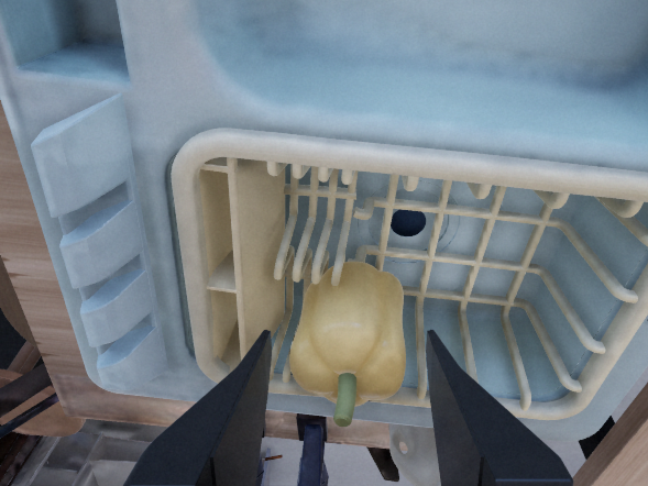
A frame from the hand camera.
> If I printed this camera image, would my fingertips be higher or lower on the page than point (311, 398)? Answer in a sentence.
The fingertips are higher in the camera image.
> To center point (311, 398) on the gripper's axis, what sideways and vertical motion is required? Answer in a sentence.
The in-plane displacement from the gripper axis to point (311, 398) amounts to 1.9 centimetres to the left and 4.4 centimetres down.
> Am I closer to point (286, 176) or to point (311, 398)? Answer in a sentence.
Point (311, 398) — that one's closer.
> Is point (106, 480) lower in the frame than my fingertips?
Yes.
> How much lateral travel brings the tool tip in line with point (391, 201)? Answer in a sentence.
It comes to 2.0 centimetres to the right.
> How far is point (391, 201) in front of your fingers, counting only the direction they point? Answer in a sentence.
I'd say 3.8 centimetres.
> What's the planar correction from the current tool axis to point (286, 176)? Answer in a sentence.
Move 3.0 centimetres to the left and 6.4 centimetres up.
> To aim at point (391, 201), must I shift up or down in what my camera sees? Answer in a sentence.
The answer is up.
